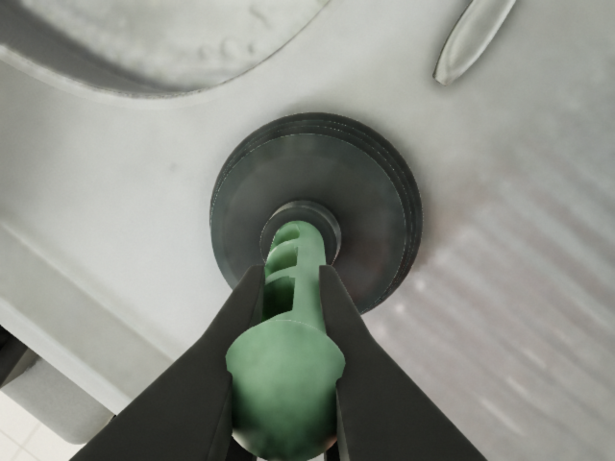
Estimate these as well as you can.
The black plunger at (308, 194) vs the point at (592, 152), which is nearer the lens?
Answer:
black plunger at (308, 194)
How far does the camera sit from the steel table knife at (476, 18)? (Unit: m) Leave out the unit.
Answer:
0.249
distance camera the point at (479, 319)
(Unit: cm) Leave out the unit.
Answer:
27.3
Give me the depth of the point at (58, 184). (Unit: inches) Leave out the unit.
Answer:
11.2
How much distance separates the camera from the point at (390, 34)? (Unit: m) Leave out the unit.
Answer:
0.257
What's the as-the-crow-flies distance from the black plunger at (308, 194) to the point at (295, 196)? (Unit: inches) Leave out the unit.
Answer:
0.2
